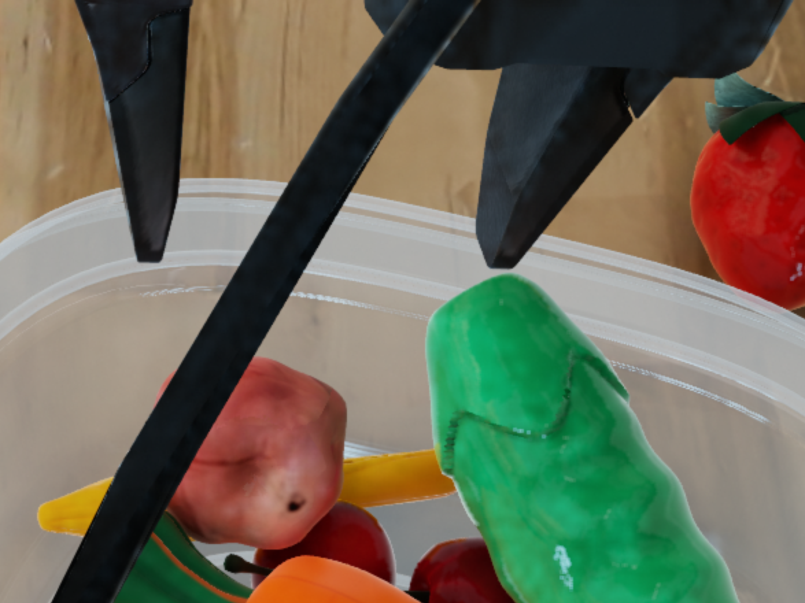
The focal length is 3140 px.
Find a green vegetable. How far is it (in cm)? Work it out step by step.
Position in the image: (546, 415)
Opposite edges: (487, 547), (655, 453)
Size in the image = sqrt((655 - 487)^2 + (547 - 453)^2) = 193 px
True size ≈ 2.9 cm
Depth = focal length * true size / size in the image = 3140 * 2.9 / 193 = 47.2 cm
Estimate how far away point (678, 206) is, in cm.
56.6
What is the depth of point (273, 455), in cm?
46.9
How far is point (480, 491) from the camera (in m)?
0.47
